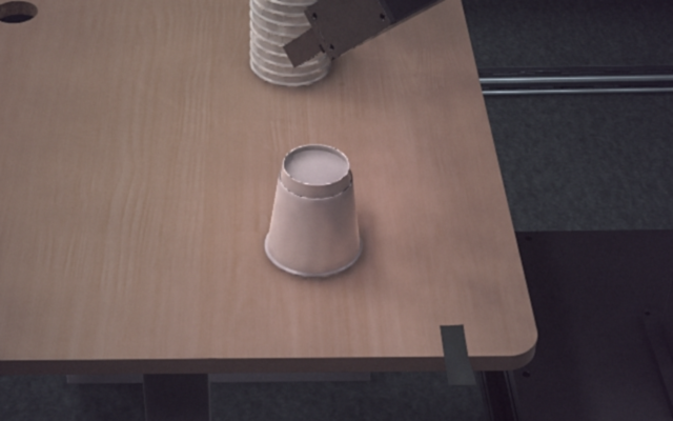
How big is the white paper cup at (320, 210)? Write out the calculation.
Actual span ~ 11.6 cm
Endpoints: (307, 276), (334, 147)
Apparent span = sqrt((334 - 307)**2 + (276 - 147)**2) = 132 px
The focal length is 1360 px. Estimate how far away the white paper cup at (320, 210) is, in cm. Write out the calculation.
Distance = focal length * actual span / apparent span = 1360 * 11.6 / 132 = 119.5 cm
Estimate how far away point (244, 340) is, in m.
1.137
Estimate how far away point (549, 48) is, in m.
2.931
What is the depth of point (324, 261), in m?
1.193
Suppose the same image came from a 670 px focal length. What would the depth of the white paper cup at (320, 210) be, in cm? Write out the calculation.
Distance = focal length * actual span / apparent span = 670 * 11.6 / 132 = 58.9 cm
